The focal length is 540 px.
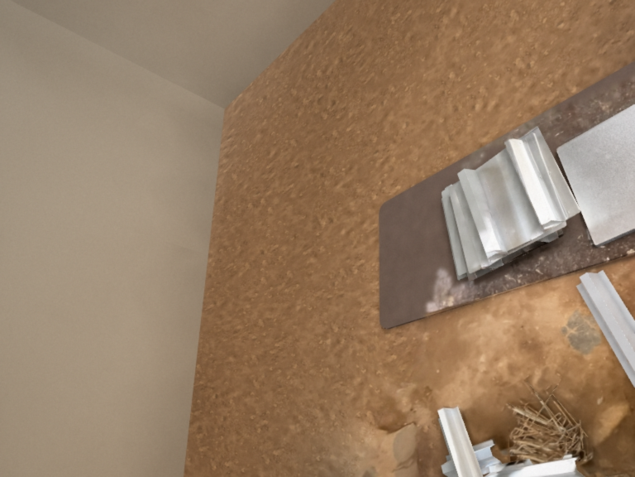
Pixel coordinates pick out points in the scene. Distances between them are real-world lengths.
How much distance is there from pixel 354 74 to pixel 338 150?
39.4 cm

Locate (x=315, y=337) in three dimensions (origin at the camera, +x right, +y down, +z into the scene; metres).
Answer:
(-0.008, 0.398, 2.179)

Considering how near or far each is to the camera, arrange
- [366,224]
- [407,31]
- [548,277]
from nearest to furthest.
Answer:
[548,277] < [366,224] < [407,31]

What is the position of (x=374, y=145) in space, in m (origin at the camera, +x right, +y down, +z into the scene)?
(0.237, -0.390, 2.266)

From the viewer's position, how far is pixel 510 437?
4.645 feet

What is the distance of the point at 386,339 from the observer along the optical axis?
187.2 cm

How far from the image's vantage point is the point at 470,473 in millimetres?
1401

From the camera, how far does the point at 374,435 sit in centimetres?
178.3

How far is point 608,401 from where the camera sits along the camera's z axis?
1.262 m

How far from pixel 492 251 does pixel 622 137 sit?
1.438 feet

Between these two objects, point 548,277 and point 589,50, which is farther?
point 589,50

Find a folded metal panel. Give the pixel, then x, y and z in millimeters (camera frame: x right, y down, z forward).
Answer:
(467, 246), at (445, 23, 1604)

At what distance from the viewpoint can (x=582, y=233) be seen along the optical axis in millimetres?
1424

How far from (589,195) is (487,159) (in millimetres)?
396

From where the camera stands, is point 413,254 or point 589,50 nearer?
point 589,50

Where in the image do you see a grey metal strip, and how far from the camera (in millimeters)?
(604, 313), 1294 millimeters

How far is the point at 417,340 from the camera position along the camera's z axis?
1761 mm

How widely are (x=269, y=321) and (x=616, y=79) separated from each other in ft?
5.425

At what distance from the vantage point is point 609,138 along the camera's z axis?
56.28 inches
